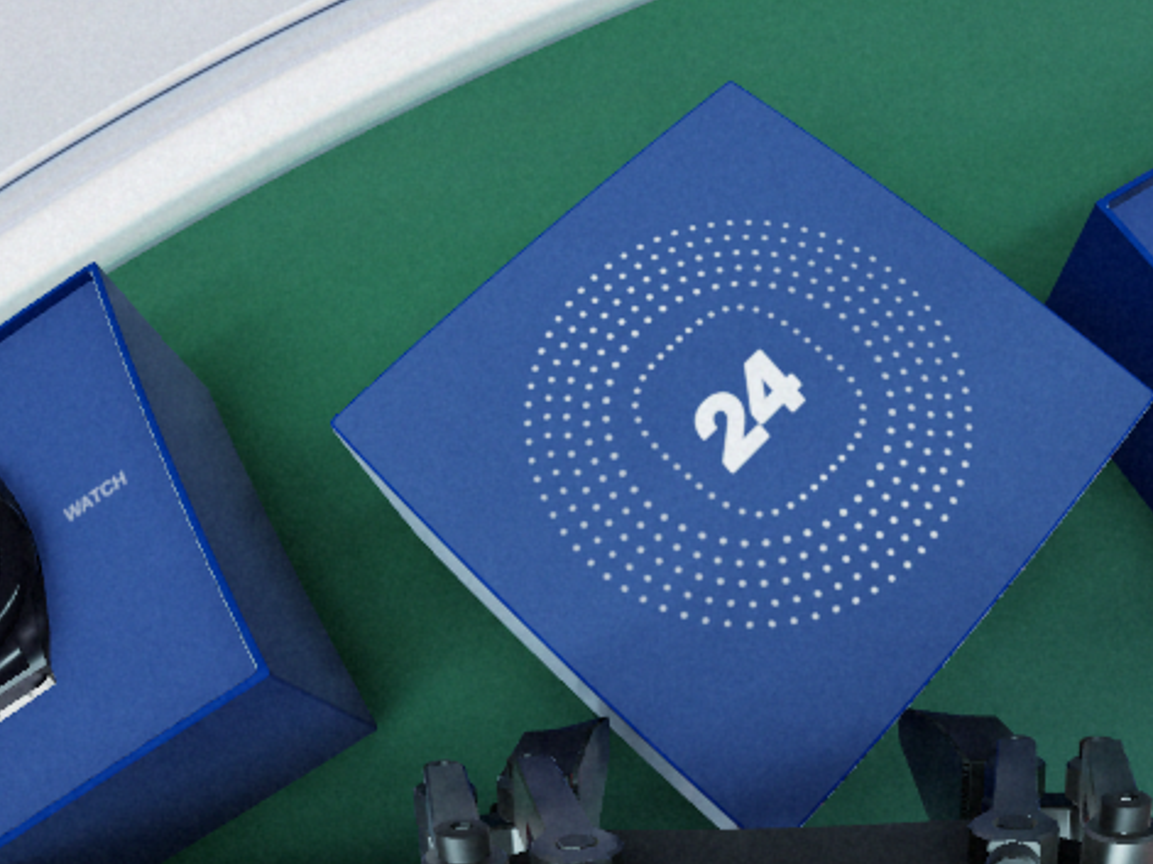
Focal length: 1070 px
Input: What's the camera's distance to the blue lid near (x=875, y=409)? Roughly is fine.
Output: Around 21 cm.
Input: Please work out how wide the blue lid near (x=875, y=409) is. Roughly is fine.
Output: Around 12 cm.
